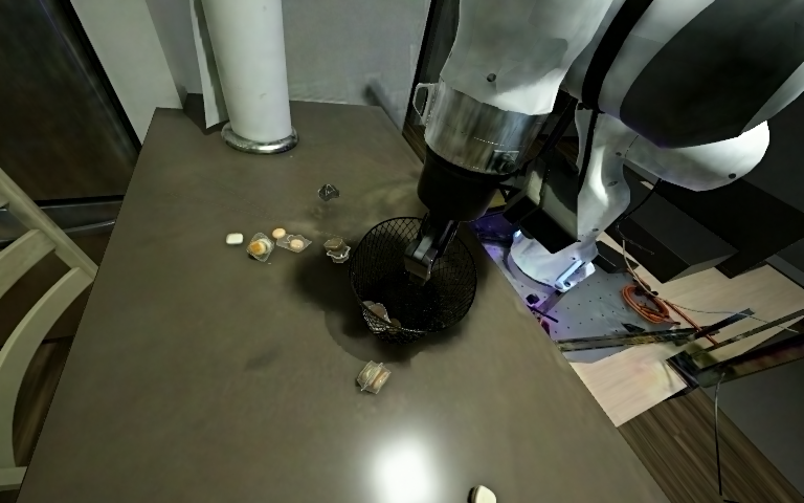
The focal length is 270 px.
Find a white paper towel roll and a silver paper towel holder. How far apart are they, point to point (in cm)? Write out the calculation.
White paper towel roll: pixel (241, 38), depth ≈ 50.4 cm
Silver paper towel holder: pixel (247, 144), depth ≈ 63.6 cm
Gap in the image plane ≈ 15.6 cm
Depth gap = 63.6 − 50.4 = 13.2 cm
Straight-line distance = √(gap in the image plane² + depth gap²) = √(15.6² + 13.2²) = 20.4 cm
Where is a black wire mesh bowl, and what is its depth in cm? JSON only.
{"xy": [418, 331], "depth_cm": 31.2}
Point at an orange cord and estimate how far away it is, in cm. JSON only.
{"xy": [642, 308], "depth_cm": 66.6}
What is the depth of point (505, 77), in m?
0.171
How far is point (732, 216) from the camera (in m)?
0.849
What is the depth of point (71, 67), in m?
0.560
